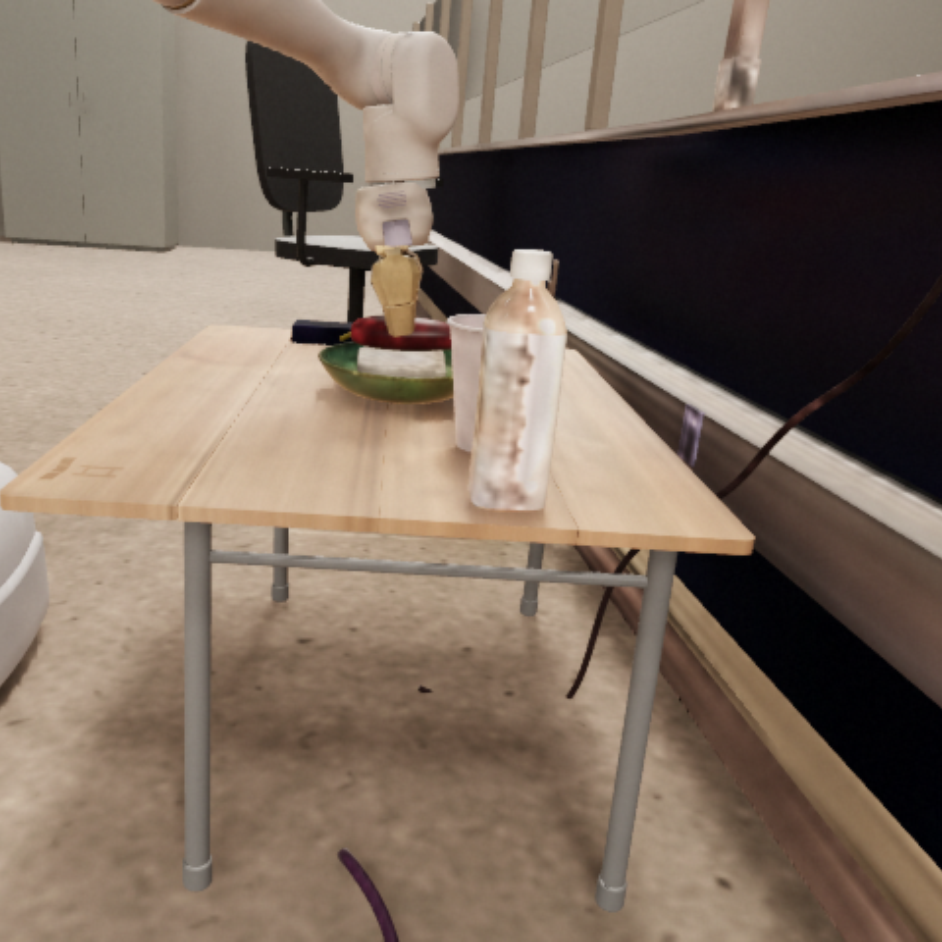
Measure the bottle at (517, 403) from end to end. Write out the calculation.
Actual span ≈ 18.4 cm
Edges: (508, 511), (529, 280)
Span in the image = sqrt((529 - 508)^2 + (511 - 280)^2) = 232 px
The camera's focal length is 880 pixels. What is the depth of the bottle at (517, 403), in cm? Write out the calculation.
Depth = focal length * actual span / span in the image = 880 * 18.4 / 232 = 69.8 cm
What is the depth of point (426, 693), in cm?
127.3
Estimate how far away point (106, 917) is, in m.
0.86
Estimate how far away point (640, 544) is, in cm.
70.2
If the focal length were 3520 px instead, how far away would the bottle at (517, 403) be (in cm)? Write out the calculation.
Depth = focal length * actual span / span in the image = 3520 * 18.4 / 232 = 279.2 cm
